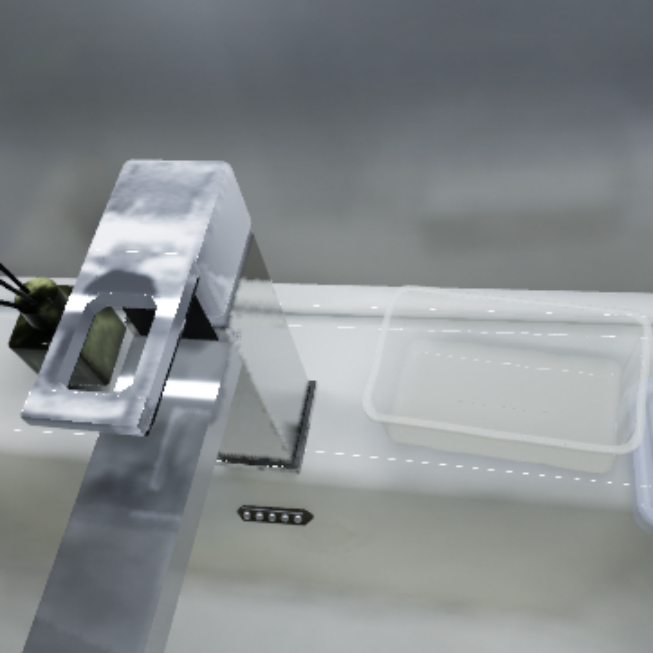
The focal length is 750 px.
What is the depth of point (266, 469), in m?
0.412
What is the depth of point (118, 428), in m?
0.237
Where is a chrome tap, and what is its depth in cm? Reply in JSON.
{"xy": [128, 534], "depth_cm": 27.1}
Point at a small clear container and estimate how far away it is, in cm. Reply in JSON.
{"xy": [610, 386], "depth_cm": 40.6}
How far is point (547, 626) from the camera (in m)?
0.472
